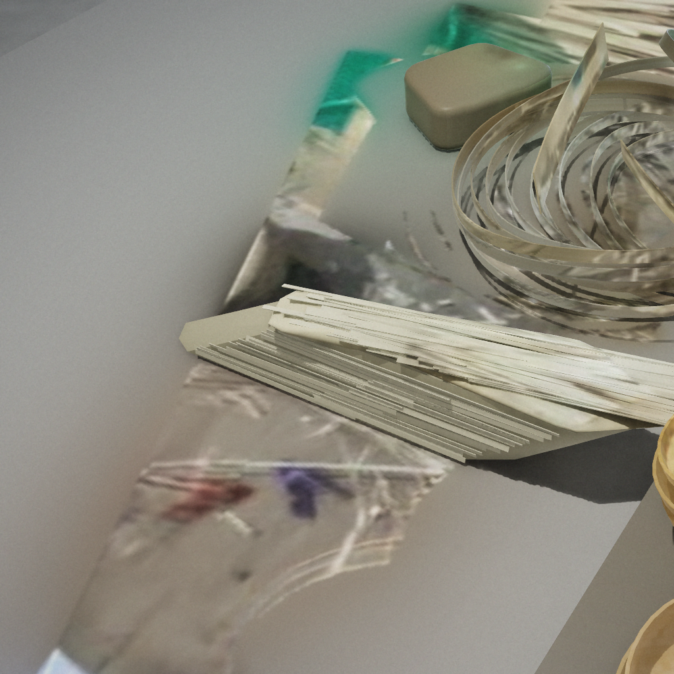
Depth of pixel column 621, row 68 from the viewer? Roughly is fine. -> 1.4 meters
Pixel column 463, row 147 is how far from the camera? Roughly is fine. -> 1.4 meters
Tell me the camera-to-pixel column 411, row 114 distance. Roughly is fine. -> 1.5 meters
